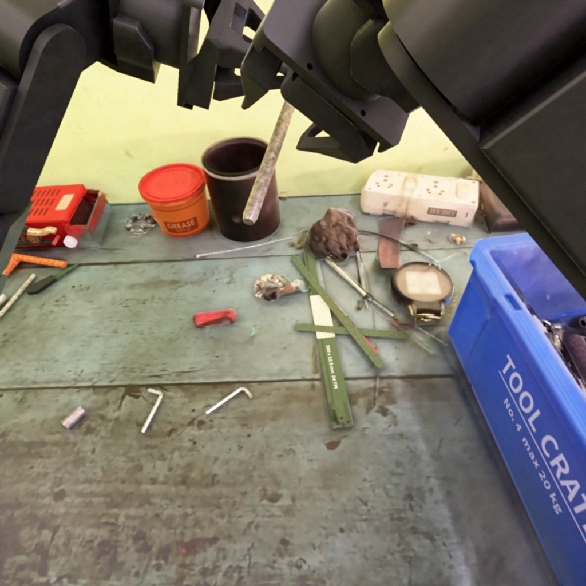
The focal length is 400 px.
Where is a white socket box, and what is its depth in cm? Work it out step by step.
Position in the image: (433, 193)
Opposite edges: (361, 190), (479, 204)
Apparent size = √((479 - 361)² + (204 - 190)²) = 119 px
True size ≈ 20.3 cm
Distance from the camera = focal length × true size / apparent size = 400 × 20.3 / 119 = 68.2 cm
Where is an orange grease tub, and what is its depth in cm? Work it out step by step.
Position in the image: (193, 222)
Opposite edges: (158, 222), (208, 208)
Apparent size = √((208 - 158)² + (222 - 208)²) = 52 px
True size ≈ 9.4 cm
Distance from the camera = focal length × true size / apparent size = 400 × 9.4 / 52 = 72.3 cm
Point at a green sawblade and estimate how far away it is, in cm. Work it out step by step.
Position in the image: (311, 327)
Opposite edges: (294, 326), (347, 330)
Apparent size = √((347 - 294)² + (330 - 326)²) = 53 px
True size ≈ 7.9 cm
Distance from the camera = focal length × true size / apparent size = 400 × 7.9 / 53 = 59.6 cm
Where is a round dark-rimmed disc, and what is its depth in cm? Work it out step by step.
Position in the image: (407, 280)
Opposite edges: (390, 280), (447, 304)
Apparent size = √((447 - 390)² + (304 - 280)²) = 62 px
True size ≈ 8.9 cm
Distance from the camera = focal length × true size / apparent size = 400 × 8.9 / 62 = 57.4 cm
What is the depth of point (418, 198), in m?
0.713
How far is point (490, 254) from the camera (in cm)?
43.5
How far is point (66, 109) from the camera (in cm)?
31.1
